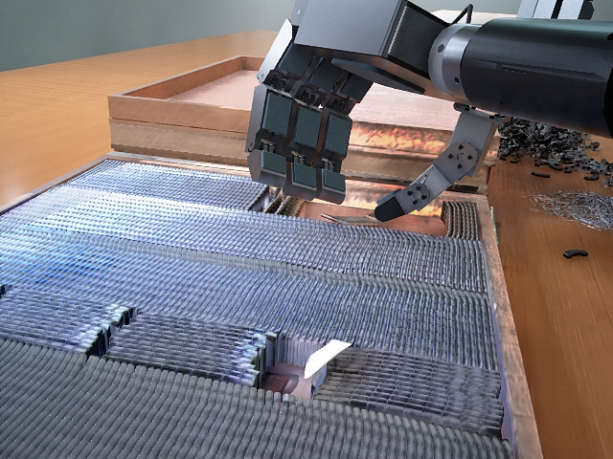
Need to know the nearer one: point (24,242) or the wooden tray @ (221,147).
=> Point (24,242)
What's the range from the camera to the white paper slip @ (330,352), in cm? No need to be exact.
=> Approximately 28 cm
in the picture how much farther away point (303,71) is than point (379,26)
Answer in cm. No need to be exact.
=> Approximately 13 cm
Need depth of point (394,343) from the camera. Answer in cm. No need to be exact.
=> Approximately 31 cm
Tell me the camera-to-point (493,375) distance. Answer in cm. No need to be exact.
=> Approximately 28 cm
